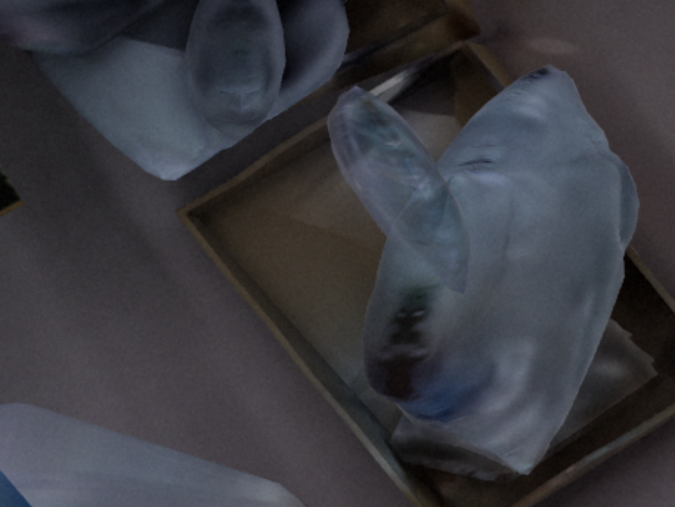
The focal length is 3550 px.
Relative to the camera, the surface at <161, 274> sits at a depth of 1.8 m.
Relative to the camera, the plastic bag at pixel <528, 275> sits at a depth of 1.7 m.
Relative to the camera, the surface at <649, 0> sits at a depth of 1.8 m.
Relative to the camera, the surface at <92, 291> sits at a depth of 1.8 m.
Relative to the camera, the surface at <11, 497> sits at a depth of 1.7 m.
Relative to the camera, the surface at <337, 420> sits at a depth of 1.8 m.
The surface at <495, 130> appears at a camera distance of 1.7 m.
